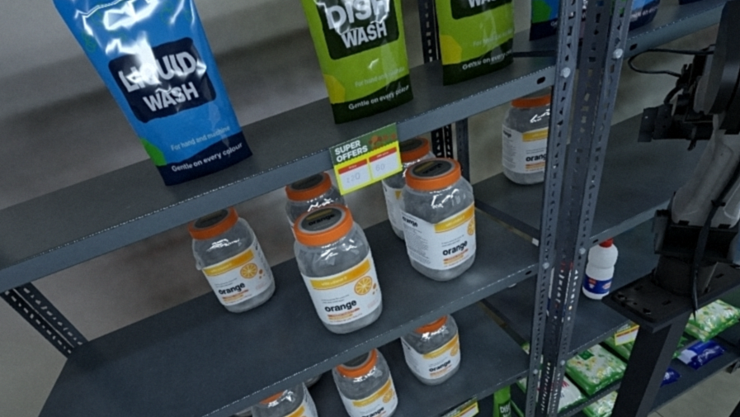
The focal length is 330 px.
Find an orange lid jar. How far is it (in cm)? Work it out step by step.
Position in the image: (376, 405)
Endpoints: (343, 402), (392, 380)
Size in pixels = √((392 − 343)² + (402 − 380)²) = 54 px
Real size ≈ 14.3 cm
Depth = focal length × real size / size in pixels = 330 × 14.3 / 54 = 87.4 cm
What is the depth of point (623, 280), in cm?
105.3
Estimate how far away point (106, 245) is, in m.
0.414
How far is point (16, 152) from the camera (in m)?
0.947
